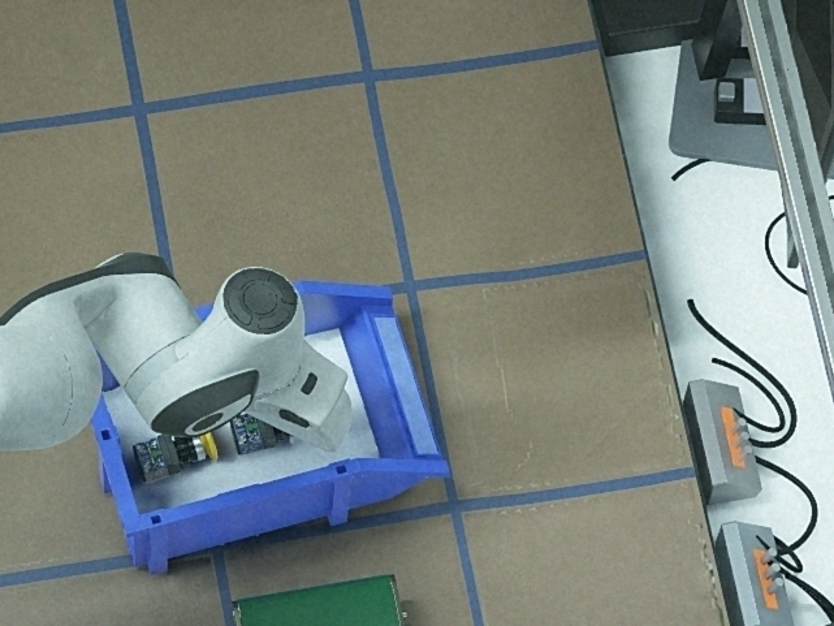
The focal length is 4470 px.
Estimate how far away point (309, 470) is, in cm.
443.9
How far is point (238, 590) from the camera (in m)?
4.42
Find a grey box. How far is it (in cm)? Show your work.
Pixel: (739, 561)
Opposite edges: (724, 588), (781, 574)
Size in pixels = √((781 − 724)² + (588 − 574)²) = 59 px
True size ≈ 5.9 cm
Distance from the camera = focal length × true size ÷ size in pixels = 4470 × 5.9 ÷ 59 = 447.0 cm
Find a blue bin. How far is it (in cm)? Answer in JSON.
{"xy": [411, 419], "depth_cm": 442.4}
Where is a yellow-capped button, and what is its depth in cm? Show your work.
Pixel: (150, 452)
Opposite edges: (138, 464), (213, 439)
Size in pixels = √((213 − 138)² + (464 − 439)²) = 79 px
True size ≈ 7.8 cm
Distance from the camera = focal length × true size ÷ size in pixels = 4470 × 7.8 ÷ 79 = 441.3 cm
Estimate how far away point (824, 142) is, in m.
4.24
